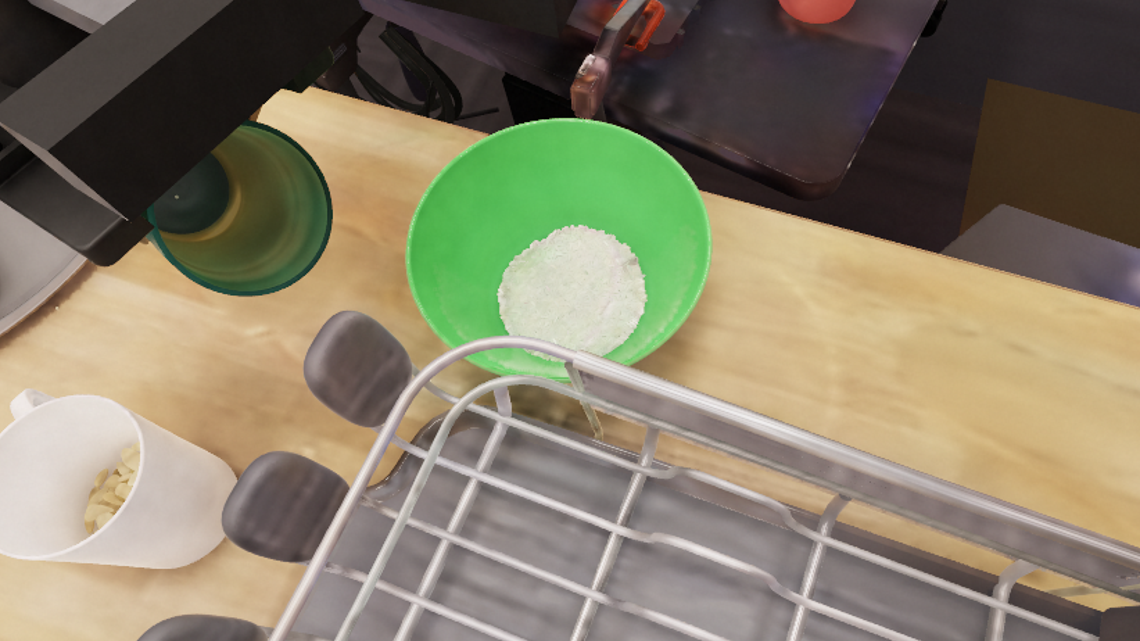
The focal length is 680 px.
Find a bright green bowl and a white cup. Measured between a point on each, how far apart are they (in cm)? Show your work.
Bright green bowl: at (587, 172), depth ~ 40.1 cm
White cup: at (39, 502), depth ~ 32.0 cm
Difference in the image plane ~ 31.1 cm
Depth difference = 40.1 - 32.0 = 8.1 cm
Total distance = sqrt(difference in the image plane**2 + depth difference**2) = sqrt(31.1**2 + 8.1**2) = 32.1 cm
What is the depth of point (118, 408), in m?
0.31
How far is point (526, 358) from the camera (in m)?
0.39
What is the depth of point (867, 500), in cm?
29.2
